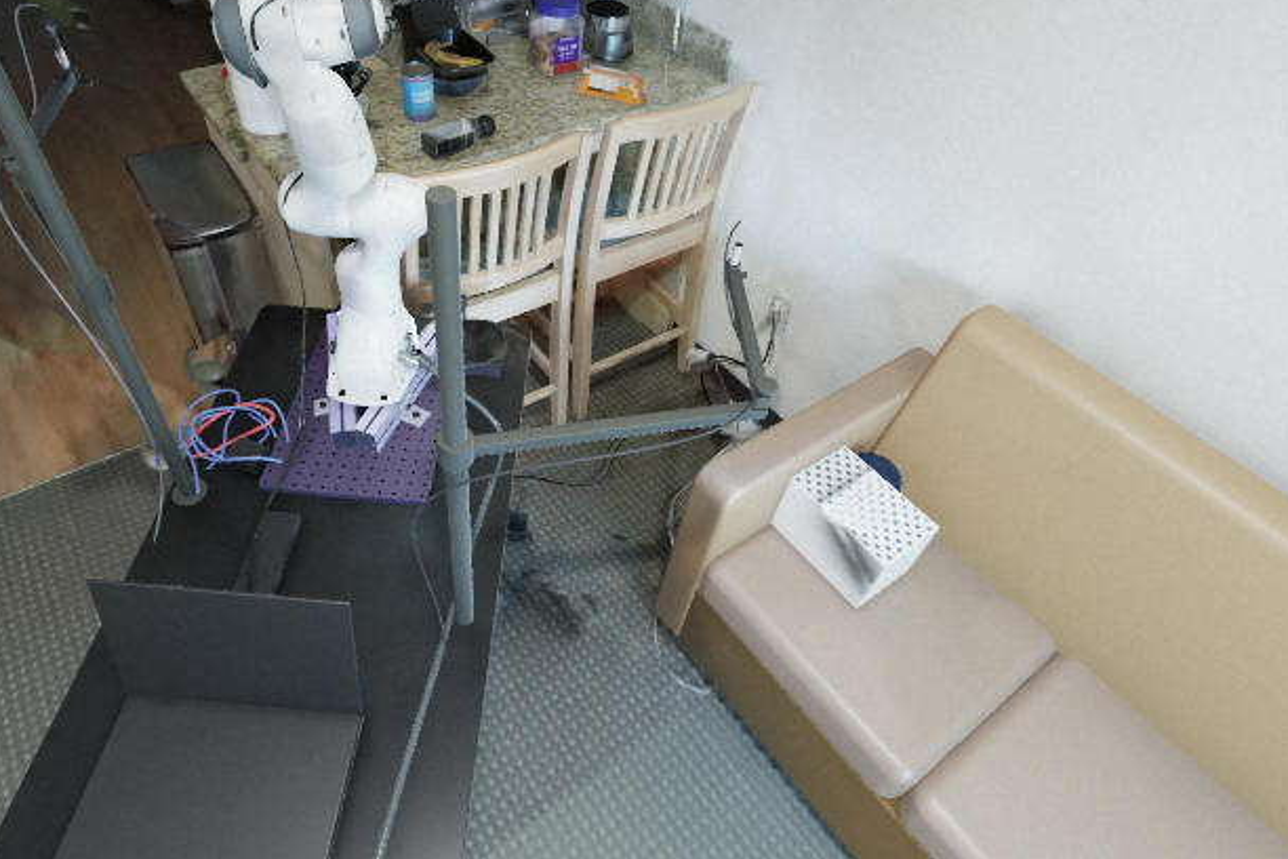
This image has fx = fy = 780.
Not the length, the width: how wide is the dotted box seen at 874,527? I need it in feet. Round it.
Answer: Roughly 1 ft.
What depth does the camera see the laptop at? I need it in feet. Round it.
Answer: It's 3 ft away.
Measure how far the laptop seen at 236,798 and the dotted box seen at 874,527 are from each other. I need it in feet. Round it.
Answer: Roughly 4 ft in a straight line.
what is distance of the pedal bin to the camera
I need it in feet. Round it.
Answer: Somewhere near 7 ft.
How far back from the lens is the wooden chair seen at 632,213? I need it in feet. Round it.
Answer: I'd estimate 7 ft.
